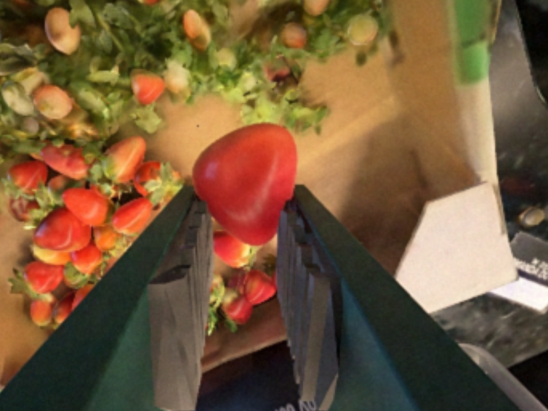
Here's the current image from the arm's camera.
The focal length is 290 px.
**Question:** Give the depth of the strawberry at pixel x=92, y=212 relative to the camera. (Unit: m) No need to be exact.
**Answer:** 0.18 m.

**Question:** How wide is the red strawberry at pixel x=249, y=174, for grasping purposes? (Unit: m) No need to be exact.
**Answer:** 0.02 m.

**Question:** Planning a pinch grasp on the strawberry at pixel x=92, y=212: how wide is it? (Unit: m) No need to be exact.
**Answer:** 0.02 m.

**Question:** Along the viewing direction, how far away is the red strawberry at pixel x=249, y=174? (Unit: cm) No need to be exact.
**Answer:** 6 cm.

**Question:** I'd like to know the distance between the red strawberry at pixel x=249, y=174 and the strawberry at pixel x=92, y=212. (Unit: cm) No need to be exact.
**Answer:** 16 cm.

